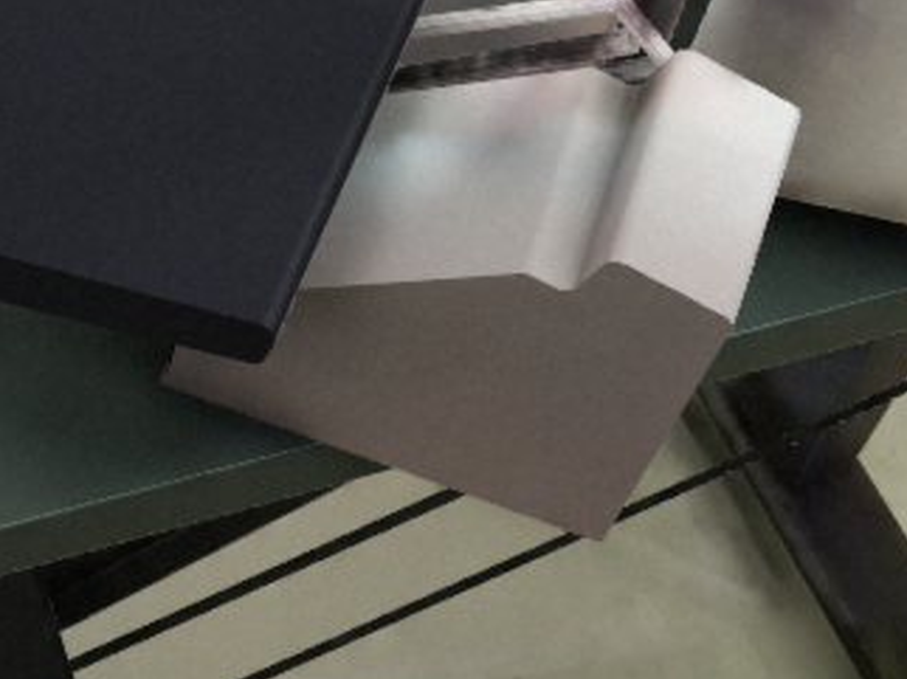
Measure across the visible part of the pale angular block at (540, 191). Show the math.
Actual span ~ 10.3 cm
Edges: (376, 462), (646, 19)
Apparent span = sqrt((646 - 376)**2 + (462 - 19)**2) = 519 px
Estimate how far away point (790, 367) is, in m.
1.23
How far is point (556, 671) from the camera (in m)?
1.25
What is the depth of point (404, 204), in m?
0.34
